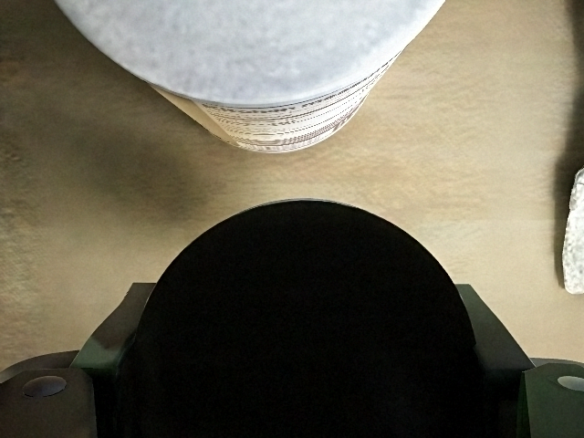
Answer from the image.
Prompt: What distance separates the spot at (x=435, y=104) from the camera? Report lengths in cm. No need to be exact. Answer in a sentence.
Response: That's 25 centimetres.

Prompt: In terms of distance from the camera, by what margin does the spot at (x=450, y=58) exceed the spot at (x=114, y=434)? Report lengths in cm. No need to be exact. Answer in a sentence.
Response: It's 17 centimetres deeper.

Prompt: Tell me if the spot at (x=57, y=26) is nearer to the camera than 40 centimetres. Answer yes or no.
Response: Yes

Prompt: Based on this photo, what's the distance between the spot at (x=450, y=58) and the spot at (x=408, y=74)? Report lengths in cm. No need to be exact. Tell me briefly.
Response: Roughly 2 centimetres in a straight line.

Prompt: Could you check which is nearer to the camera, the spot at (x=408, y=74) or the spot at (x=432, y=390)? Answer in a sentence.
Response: The spot at (x=432, y=390) is closer.

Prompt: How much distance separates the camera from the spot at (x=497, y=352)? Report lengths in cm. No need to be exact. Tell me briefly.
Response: Around 9 centimetres.

